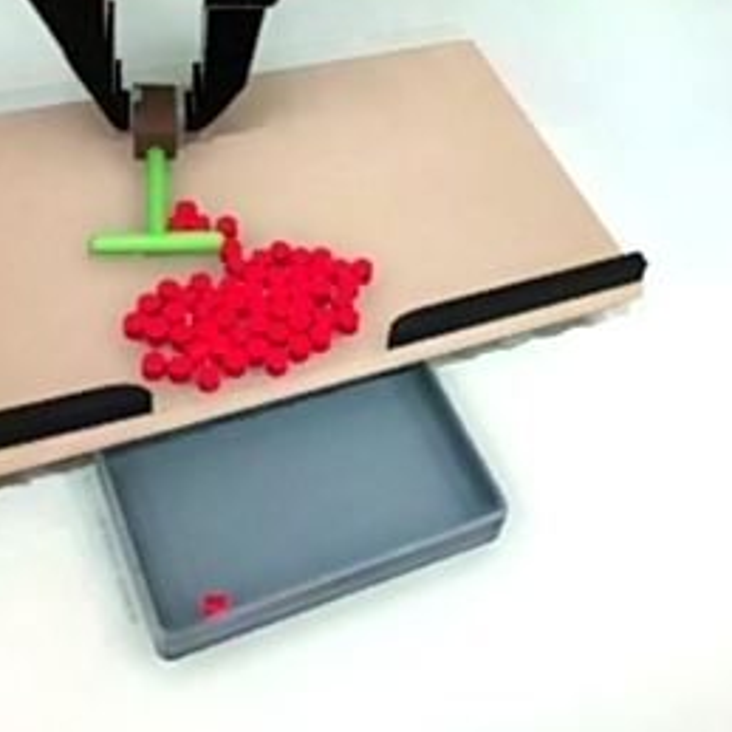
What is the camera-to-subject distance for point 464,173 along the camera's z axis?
35.7cm

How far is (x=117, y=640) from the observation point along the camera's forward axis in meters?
0.282

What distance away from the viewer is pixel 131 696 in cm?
27.5

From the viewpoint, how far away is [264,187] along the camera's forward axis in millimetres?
345

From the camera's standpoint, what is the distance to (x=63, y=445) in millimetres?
290

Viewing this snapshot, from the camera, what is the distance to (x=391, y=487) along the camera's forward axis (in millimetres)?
308

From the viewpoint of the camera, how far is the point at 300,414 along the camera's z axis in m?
0.318

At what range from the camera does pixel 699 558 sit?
12.07 inches

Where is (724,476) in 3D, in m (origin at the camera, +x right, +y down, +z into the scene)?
(0.093, 0.028, 0.322)

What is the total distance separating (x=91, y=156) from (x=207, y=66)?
0.150 feet

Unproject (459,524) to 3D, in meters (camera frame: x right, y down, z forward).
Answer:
(0.023, 0.037, 0.303)

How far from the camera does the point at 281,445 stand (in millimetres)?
312

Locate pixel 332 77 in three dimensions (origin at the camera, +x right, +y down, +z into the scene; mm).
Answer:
(-10, -89, 378)
